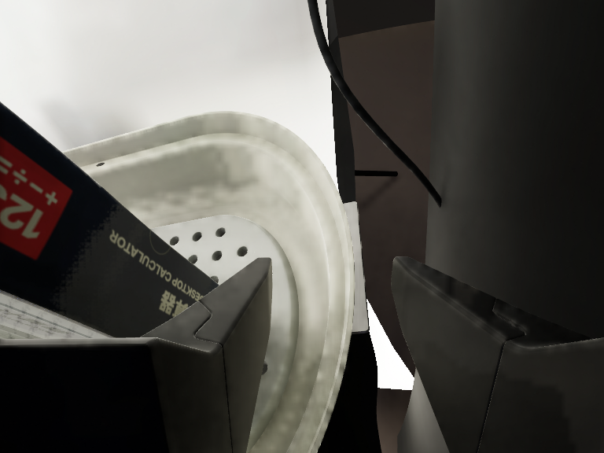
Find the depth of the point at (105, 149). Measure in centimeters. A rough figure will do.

23 centimeters

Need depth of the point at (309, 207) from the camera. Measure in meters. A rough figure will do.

0.18 meters

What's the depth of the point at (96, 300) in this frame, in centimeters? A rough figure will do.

11 centimeters

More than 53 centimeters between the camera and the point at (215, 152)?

No

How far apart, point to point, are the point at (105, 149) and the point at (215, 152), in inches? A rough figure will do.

3 inches

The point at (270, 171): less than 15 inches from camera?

Yes

